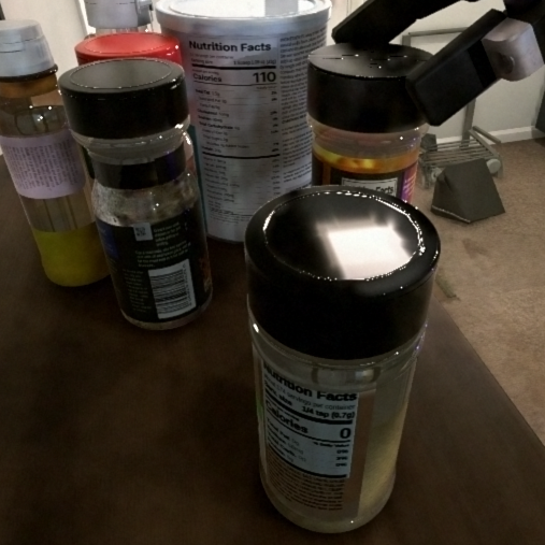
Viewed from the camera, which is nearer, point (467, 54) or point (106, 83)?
point (467, 54)

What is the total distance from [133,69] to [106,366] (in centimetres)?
14.4

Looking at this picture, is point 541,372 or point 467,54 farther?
point 541,372

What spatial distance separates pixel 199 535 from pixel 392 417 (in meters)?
0.090

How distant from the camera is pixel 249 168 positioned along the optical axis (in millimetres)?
293

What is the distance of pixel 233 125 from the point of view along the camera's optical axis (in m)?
0.276

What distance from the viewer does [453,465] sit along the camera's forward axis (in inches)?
8.08

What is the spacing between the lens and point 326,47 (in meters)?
0.208

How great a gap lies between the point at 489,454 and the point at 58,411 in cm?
19.2

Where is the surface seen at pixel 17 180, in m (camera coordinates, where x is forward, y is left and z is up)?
(0.258, 0.133, 0.049)

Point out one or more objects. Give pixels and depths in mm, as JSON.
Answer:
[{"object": "seasoning shaker", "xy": [355, 447], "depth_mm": 153}, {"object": "dark spice jar", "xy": [151, 281], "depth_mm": 246}]

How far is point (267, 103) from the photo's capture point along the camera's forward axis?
0.883 feet

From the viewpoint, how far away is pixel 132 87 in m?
0.191

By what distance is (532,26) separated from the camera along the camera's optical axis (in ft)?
0.462

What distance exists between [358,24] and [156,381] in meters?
0.196

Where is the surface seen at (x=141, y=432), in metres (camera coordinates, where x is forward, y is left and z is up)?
(0.224, 0.057, -0.070)

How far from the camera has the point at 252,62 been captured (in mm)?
254

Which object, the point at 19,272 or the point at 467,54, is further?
the point at 19,272
